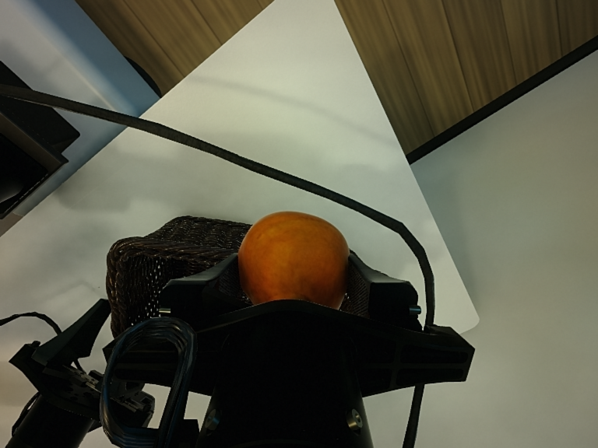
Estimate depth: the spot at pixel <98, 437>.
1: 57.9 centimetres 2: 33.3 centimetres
1
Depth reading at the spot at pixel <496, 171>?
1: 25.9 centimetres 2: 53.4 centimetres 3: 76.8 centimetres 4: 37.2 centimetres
3
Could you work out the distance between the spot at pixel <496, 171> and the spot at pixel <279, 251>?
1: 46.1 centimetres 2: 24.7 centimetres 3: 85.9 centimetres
3
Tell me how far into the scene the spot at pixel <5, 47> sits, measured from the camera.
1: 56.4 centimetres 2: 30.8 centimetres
1
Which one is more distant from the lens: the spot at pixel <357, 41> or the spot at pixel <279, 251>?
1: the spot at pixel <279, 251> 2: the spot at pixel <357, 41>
2
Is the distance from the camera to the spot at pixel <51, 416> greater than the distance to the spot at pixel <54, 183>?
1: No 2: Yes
1
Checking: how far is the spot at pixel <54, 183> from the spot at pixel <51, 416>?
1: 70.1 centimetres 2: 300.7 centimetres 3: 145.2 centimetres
1
